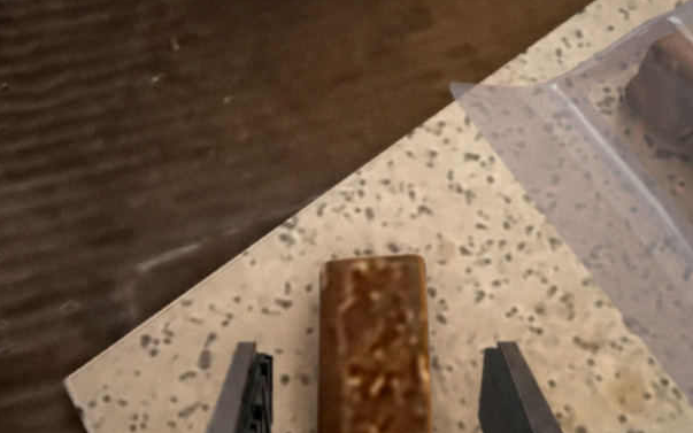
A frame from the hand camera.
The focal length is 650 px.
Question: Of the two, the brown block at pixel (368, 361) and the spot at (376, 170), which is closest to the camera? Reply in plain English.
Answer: Should be the brown block at pixel (368, 361).

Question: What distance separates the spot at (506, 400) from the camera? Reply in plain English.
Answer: Roughly 12.2 cm from the viewpoint.

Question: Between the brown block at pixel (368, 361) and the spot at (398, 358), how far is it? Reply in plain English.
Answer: Roughly 0.8 cm.

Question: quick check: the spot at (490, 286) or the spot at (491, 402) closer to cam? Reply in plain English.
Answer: The spot at (491, 402).

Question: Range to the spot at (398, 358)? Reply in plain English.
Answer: Estimated at 16.7 cm.

